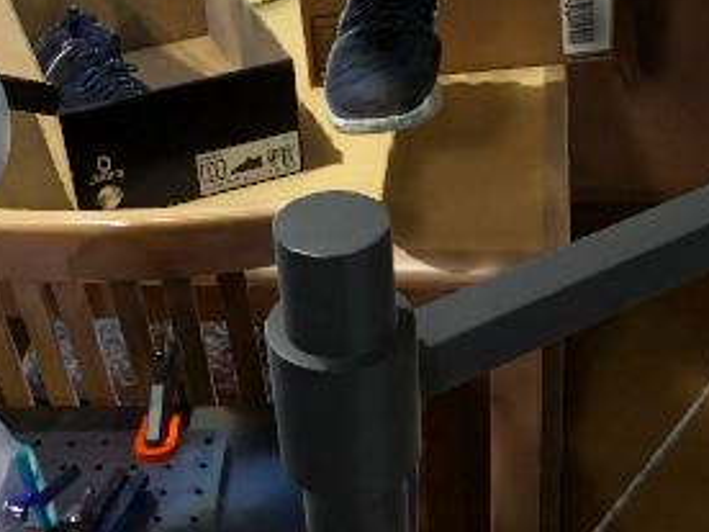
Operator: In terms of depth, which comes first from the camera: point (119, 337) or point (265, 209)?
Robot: point (265, 209)
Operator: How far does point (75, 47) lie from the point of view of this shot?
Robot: about 1.38m
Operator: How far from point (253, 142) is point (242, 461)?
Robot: about 0.38m
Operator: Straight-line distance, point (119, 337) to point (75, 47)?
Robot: about 0.39m
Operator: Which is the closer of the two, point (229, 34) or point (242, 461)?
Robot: point (242, 461)
